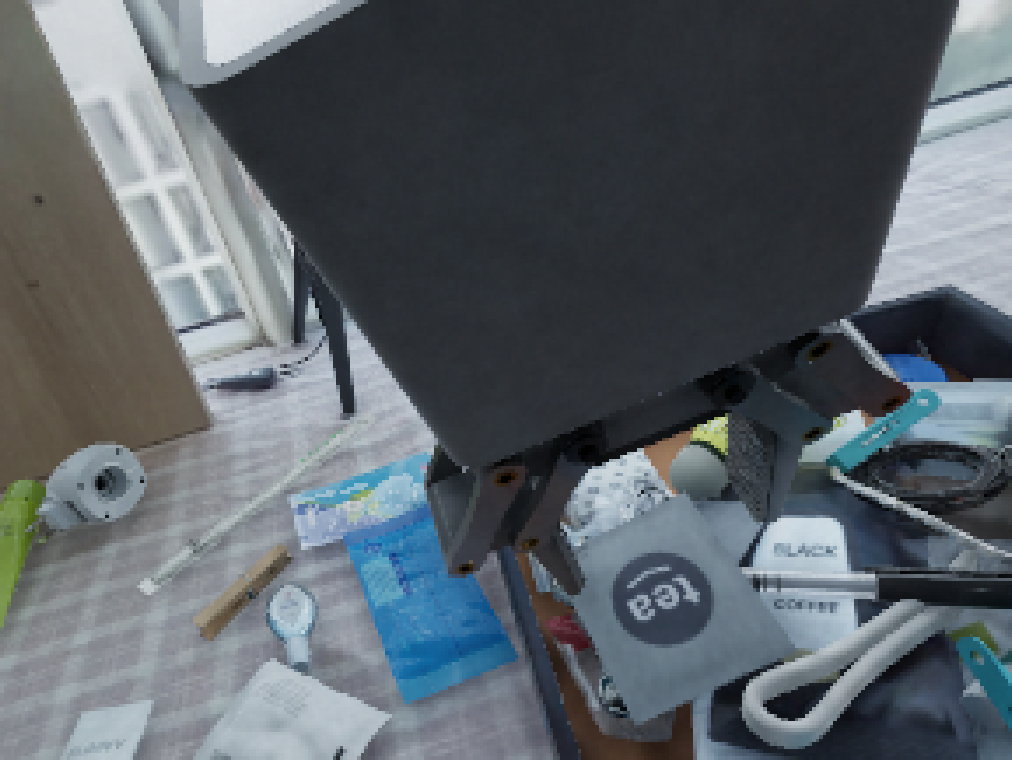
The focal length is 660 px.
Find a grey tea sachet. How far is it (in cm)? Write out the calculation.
Location: (639, 621)
Opposite edges: (627, 518), (717, 689)
Size in pixels = √((717 - 627)² + (689 - 518)²) = 193 px
Real size ≈ 7.7 cm
Distance from the camera = focal length × real size / size in pixels = 660 × 7.7 / 193 = 26.3 cm
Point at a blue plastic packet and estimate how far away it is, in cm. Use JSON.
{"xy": [428, 660], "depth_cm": 34.3}
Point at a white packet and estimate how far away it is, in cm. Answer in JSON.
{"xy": [253, 754], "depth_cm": 29.9}
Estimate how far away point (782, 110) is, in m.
0.092
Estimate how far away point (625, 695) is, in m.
0.259
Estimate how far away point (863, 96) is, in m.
0.093
